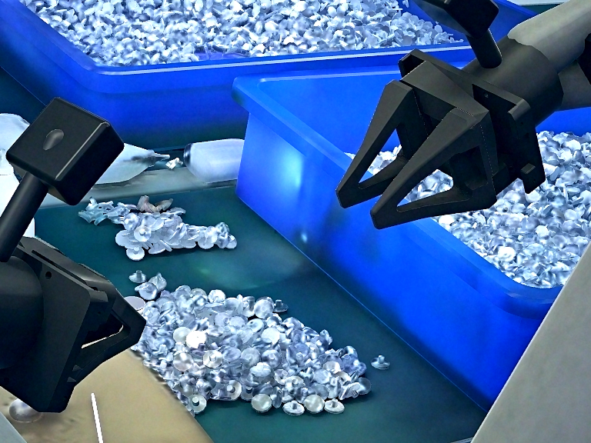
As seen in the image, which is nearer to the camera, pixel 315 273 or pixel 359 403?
pixel 359 403

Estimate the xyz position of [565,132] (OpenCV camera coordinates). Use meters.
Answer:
(0.273, -0.090, 1.397)

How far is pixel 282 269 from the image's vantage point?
1.09 m

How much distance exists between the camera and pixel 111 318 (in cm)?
76.8

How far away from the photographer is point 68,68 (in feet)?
4.08

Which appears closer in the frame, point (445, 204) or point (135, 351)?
point (445, 204)

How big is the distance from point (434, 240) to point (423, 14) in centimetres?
84.3

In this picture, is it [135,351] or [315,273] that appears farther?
[315,273]

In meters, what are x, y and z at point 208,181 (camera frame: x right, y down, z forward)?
(-0.077, -0.036, 1.218)

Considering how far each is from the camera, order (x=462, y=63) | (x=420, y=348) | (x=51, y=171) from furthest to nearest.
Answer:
(x=462, y=63), (x=420, y=348), (x=51, y=171)

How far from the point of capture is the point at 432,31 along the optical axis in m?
1.69

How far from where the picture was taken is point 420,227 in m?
0.95

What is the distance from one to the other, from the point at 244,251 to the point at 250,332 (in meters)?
0.18

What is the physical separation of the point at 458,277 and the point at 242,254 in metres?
0.23

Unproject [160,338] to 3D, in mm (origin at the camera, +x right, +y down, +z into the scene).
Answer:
(-91, 79, 934)

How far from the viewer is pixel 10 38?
4.573 feet

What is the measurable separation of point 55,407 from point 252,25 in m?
1.01

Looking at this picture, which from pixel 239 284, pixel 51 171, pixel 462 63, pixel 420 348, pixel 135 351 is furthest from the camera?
pixel 462 63

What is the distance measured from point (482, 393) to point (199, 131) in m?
0.47

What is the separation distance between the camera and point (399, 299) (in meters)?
1.01

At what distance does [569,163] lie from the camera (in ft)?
4.21

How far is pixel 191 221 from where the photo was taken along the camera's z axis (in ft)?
3.79

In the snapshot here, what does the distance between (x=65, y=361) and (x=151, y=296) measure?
0.36m
